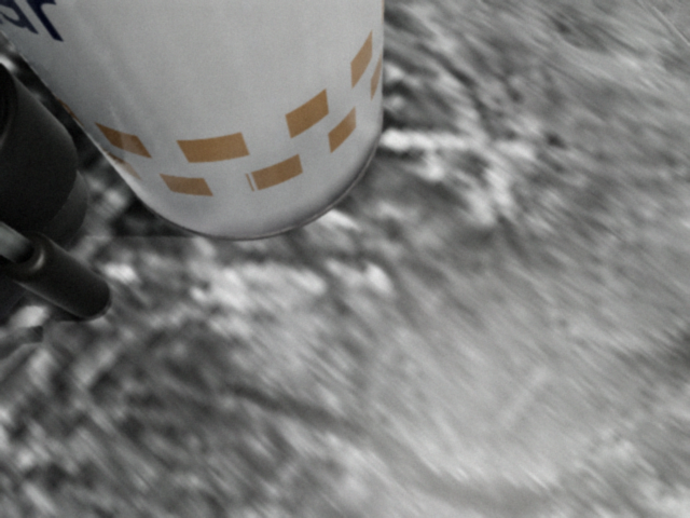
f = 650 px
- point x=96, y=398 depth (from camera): 156 millimetres.
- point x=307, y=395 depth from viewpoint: 154 millimetres.
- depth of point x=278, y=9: 94 millimetres.
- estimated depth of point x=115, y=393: 156 millimetres.
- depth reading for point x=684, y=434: 148 millimetres.
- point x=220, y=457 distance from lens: 150 millimetres.
